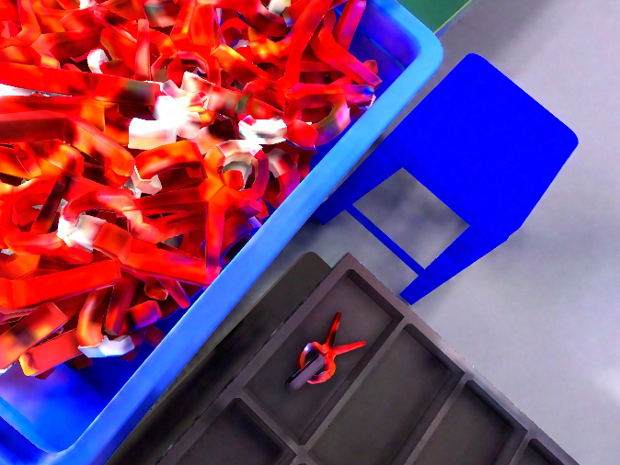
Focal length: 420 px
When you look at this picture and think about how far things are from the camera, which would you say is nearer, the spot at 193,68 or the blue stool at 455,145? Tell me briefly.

Looks like the spot at 193,68.

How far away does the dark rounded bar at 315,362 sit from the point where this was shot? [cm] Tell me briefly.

About 45.6 centimetres from the camera.

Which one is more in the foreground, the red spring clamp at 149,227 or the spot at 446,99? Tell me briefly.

Looks like the red spring clamp at 149,227.

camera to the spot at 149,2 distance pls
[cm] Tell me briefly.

Maybe 24.5 centimetres.

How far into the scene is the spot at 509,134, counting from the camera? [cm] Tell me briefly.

About 78.6 centimetres.

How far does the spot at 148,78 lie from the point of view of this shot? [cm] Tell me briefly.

23.3 centimetres or so.

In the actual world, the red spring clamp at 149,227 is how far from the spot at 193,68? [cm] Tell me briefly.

Close to 10.3 centimetres.

